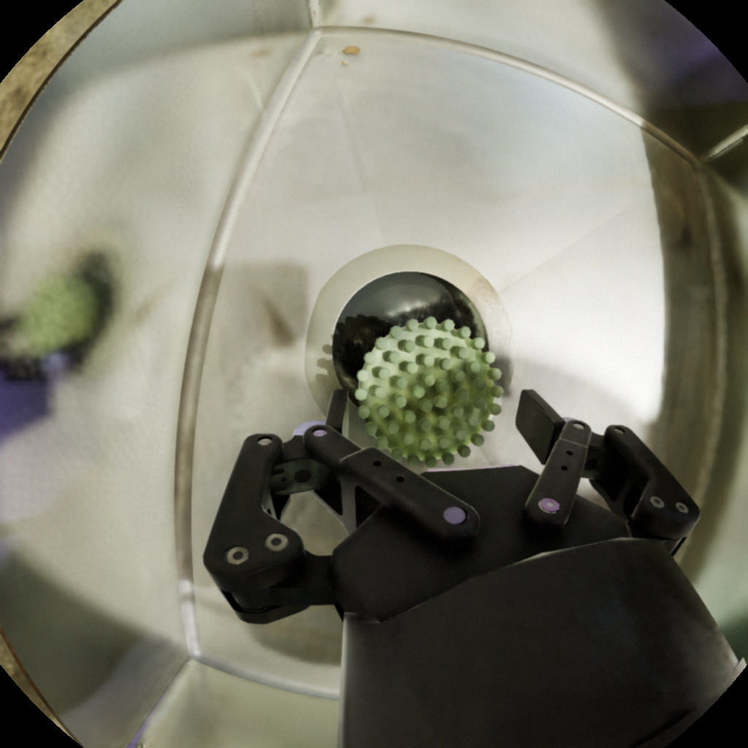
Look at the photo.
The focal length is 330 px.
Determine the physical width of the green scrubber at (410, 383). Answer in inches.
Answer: Somewhere near 2.4 in.
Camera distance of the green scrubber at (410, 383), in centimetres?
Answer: Its depth is about 13.9 cm.
